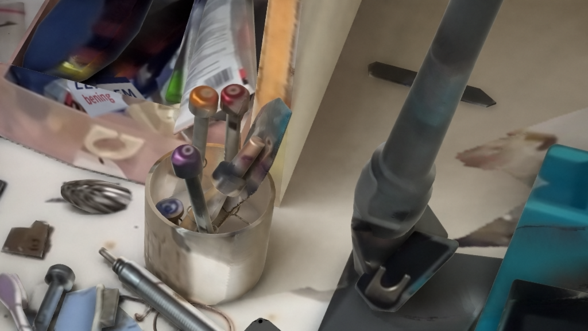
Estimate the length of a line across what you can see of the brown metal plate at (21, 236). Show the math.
Real size ≈ 2.6 cm
Endpoints: (8, 234), (45, 242)
Size in the image = √((45 - 8)² + (242 - 234)²) = 38 px
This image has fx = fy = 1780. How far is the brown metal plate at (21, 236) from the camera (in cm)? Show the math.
Depth = focal length · real size / size in the image = 1780 · 2.6 / 38 = 121.8 cm
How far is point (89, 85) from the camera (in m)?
1.25
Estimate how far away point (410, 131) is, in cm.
103.7
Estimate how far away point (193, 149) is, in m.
1.10
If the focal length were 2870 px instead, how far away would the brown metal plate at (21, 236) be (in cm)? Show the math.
Depth = focal length · real size / size in the image = 2870 · 2.6 / 38 = 196.4 cm
